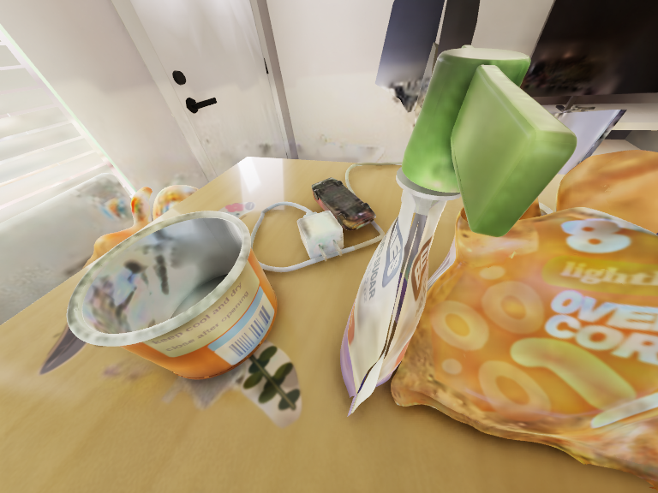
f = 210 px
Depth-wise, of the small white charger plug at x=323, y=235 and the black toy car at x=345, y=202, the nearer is the small white charger plug.
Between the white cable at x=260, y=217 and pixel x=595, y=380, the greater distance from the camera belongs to the white cable at x=260, y=217.
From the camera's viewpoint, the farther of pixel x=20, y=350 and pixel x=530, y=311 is pixel x=20, y=350.
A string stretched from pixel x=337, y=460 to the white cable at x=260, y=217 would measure 20 cm.
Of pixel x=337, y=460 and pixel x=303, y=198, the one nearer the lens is pixel x=337, y=460.
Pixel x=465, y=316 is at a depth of 9 cm.
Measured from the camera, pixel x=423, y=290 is 6 cm away.
